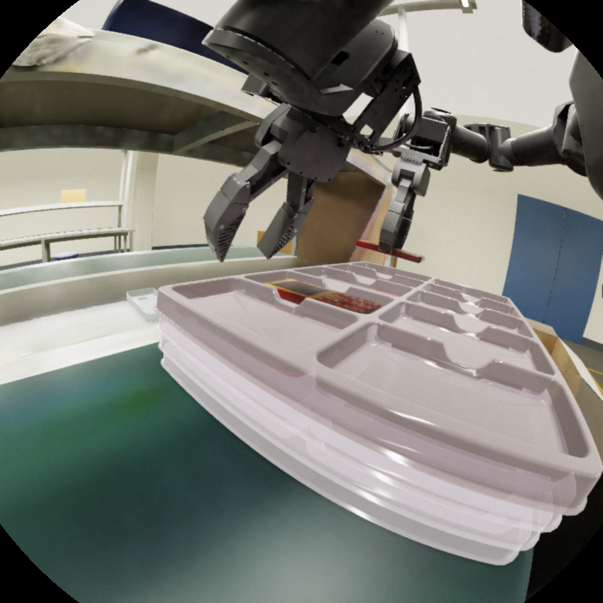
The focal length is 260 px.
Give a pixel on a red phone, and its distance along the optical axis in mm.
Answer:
[403, 255], 438 mm

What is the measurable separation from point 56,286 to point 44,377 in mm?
421

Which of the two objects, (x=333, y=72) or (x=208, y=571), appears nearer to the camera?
(x=208, y=571)

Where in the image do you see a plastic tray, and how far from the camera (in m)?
(463,385), 0.145 m

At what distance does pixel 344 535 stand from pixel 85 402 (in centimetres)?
22.3

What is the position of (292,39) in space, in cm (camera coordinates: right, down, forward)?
(-0.5, -13.6, 8.5)

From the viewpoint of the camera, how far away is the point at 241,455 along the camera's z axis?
6.00 inches

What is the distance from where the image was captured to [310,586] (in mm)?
69

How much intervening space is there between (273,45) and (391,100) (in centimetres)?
11.4

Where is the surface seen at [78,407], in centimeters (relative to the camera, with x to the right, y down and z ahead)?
(-19.0, 9.0, 14.9)

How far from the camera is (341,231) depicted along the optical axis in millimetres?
999

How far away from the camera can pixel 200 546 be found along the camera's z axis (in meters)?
0.082

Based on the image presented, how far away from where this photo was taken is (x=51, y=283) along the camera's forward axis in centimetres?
42.5

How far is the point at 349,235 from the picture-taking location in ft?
3.214

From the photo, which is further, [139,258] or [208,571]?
[139,258]

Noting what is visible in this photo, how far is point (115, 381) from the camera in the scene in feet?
0.642

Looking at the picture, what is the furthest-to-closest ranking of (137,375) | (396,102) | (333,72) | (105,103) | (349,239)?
(349,239)
(105,103)
(137,375)
(396,102)
(333,72)

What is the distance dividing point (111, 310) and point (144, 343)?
0.146 m

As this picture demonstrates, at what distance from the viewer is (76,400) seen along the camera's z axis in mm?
155
